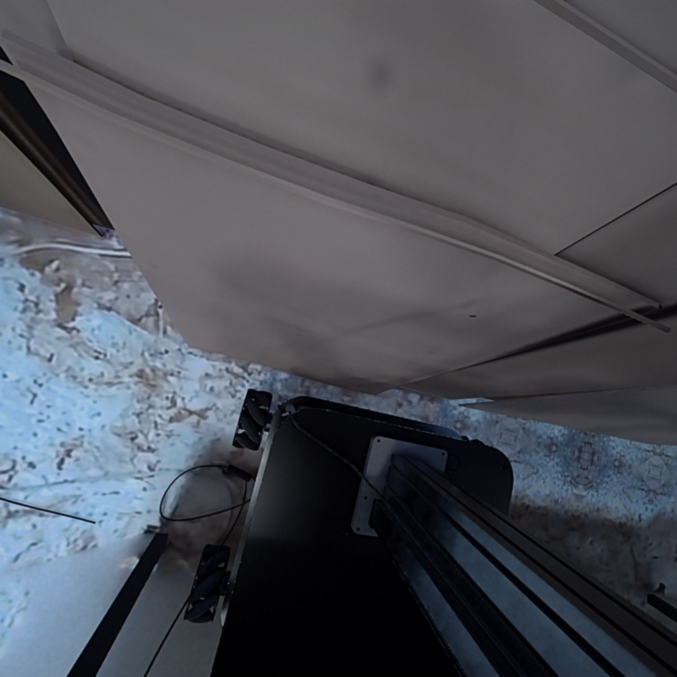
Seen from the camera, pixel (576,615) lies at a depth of 240 mm.
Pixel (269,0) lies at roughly 153 mm from the camera.
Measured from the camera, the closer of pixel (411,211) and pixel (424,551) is pixel (411,211).
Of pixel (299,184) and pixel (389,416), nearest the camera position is pixel (299,184).
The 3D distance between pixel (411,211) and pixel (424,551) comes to 427 mm.
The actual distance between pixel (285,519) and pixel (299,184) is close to 574 mm.
